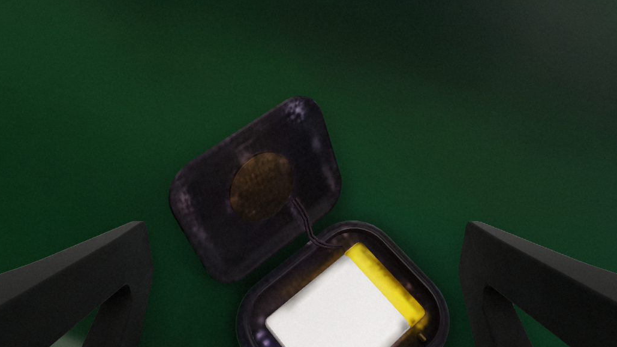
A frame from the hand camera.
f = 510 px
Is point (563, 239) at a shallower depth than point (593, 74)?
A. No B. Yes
B. Yes
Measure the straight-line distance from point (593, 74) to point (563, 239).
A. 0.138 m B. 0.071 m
B. 0.071 m
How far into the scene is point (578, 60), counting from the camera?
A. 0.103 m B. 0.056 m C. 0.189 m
C. 0.189 m
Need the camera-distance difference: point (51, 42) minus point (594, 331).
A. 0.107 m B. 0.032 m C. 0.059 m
A. 0.107 m
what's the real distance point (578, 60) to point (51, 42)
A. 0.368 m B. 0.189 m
B. 0.189 m
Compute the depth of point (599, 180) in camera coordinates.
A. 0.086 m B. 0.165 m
B. 0.165 m
